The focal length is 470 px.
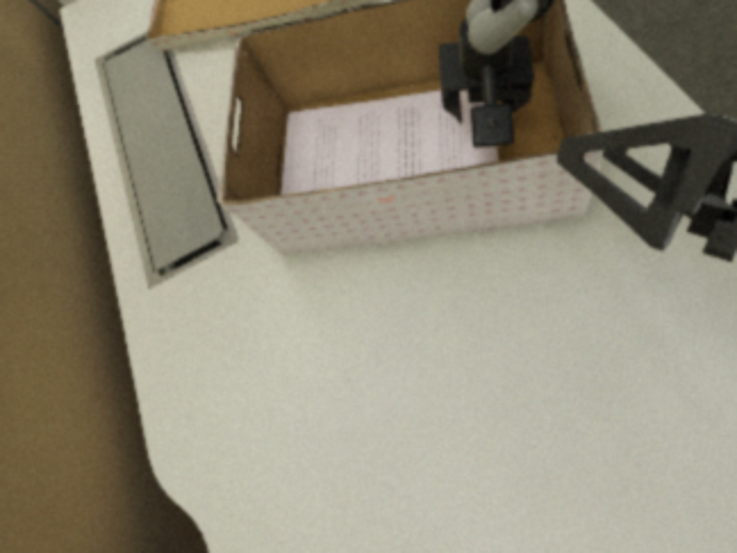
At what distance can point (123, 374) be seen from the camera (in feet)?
2.259

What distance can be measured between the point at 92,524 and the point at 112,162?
0.515 m

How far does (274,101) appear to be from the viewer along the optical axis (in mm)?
666

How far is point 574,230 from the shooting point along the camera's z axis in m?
0.535

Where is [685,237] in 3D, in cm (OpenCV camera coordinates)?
(36.3, -4.7, 49.6)

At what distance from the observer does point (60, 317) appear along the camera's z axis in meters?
0.631

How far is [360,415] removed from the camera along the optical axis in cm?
54.4

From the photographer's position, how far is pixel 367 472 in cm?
52.3

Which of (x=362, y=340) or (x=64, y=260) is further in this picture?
(x=64, y=260)

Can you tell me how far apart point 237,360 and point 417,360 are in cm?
22.5

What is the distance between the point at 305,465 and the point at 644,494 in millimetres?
346

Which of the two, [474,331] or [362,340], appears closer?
[474,331]

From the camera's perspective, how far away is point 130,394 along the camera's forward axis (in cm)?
68.2

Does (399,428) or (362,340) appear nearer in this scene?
(399,428)

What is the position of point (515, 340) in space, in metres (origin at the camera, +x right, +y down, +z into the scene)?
(0.170, 0.067, 0.518)

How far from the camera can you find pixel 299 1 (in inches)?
30.57

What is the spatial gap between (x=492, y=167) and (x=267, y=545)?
1.491 feet
